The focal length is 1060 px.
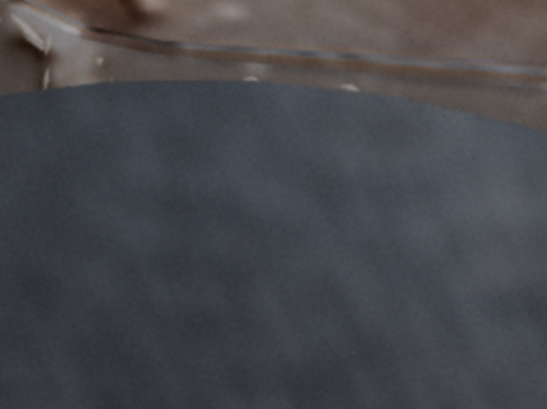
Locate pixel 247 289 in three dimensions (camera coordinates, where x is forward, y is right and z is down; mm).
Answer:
(92, -2, 7)

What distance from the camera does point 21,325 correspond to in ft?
0.30

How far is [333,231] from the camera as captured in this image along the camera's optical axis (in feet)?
0.30

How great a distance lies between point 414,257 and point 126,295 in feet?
0.08

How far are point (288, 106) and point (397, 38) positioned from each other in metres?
0.06

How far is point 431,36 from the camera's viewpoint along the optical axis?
143 millimetres

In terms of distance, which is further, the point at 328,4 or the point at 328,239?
the point at 328,4

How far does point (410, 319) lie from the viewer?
9.2 centimetres

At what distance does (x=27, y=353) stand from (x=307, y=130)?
0.03m

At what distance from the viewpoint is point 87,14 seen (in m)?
0.15

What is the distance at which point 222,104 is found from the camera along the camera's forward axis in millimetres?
91

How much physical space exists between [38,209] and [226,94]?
0.02 meters

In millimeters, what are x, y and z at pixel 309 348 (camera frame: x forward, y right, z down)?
(92, 3, 13)

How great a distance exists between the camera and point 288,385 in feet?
0.30

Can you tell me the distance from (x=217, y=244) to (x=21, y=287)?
1.7cm

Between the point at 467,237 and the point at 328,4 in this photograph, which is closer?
the point at 467,237

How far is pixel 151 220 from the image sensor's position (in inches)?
3.59

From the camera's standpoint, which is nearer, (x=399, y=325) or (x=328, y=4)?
(x=399, y=325)

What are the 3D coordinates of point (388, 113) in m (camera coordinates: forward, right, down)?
(0.091, 0.010, -0.008)

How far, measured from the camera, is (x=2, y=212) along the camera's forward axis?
0.09 meters

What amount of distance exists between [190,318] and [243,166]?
0.55 inches
